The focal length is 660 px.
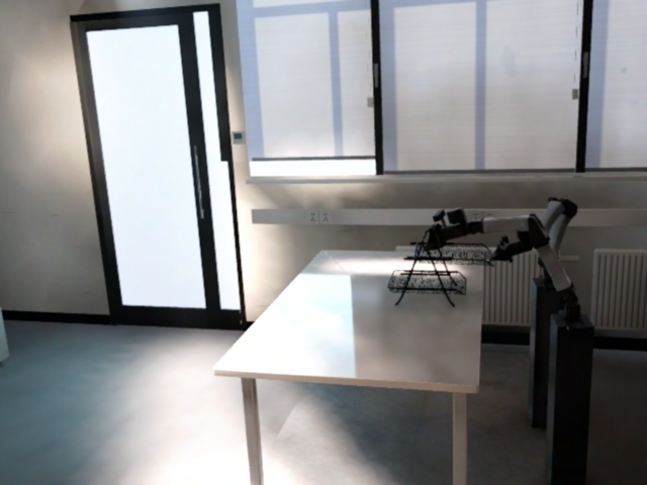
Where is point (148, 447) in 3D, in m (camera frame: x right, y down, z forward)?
(-0.879, 1.026, 3.288)

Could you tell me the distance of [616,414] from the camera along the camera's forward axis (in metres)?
3.364

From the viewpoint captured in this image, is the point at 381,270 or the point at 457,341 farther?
the point at 381,270

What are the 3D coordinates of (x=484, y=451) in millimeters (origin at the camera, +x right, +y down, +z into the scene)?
(763, 987, 3104)

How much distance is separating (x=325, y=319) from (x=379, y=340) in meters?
0.327

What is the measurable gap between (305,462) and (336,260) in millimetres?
1138

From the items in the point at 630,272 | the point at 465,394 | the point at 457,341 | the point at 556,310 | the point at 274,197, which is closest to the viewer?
the point at 465,394

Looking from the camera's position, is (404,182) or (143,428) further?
(404,182)

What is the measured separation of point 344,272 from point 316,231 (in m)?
0.961

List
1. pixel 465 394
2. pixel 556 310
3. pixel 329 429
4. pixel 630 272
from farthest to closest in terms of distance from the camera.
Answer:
pixel 630 272
pixel 329 429
pixel 556 310
pixel 465 394

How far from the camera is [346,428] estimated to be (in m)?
3.360

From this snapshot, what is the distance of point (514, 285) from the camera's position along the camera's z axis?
4092mm

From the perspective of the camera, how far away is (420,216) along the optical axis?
4.179m

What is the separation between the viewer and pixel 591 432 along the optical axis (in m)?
3.211

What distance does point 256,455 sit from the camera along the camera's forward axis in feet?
8.202

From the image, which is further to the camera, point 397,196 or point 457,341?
point 397,196

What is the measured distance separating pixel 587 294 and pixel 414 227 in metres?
1.144

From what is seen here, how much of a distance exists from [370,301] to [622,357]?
6.355 ft

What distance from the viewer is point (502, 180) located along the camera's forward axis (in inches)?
157.34

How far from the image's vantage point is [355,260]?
370.1 centimetres

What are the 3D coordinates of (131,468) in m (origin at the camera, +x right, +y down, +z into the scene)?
(-0.909, 1.072, 3.113)

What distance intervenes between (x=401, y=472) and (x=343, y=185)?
193.9cm

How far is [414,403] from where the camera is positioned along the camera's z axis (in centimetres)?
357.9
